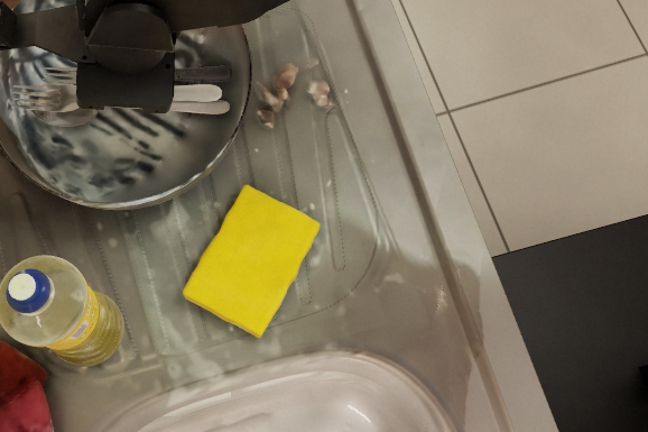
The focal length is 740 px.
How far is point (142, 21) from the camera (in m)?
0.430
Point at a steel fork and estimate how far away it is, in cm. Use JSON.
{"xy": [68, 101], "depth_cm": 60.7}
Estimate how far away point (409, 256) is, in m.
0.666
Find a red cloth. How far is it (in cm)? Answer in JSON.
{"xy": [1, 419], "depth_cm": 57.3}
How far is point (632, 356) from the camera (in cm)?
120.7
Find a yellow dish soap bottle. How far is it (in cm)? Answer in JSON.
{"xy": [96, 327], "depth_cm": 53.4}
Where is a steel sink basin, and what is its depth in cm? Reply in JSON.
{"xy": [416, 388], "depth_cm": 63.1}
